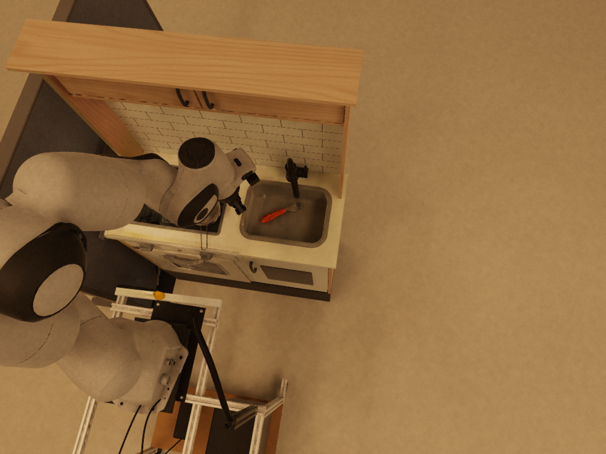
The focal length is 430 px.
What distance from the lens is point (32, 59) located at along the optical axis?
0.785 m

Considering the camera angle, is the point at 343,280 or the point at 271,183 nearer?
the point at 271,183

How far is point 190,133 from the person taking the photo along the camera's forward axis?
114.4 cm

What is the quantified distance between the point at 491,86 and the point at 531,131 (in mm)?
297

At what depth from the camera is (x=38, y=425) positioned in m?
1.703

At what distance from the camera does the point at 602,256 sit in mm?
1804

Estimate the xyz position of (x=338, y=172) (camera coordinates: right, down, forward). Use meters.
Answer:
(0.103, -0.156, 1.232)

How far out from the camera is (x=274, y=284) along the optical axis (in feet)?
5.225

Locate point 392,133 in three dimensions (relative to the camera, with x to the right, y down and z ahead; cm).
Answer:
(42.4, -44.6, 203.7)

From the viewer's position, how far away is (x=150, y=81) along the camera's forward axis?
2.481ft

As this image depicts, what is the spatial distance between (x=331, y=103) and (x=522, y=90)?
1744 mm

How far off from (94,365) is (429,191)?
62.11 inches

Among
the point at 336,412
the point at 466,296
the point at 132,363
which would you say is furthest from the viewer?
the point at 466,296

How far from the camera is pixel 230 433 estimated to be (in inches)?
52.77

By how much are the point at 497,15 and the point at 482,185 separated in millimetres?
983

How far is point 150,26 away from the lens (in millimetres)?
1590

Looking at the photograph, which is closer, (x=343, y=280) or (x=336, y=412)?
(x=336, y=412)

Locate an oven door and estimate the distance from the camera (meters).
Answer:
(228, 266), 1.371 meters
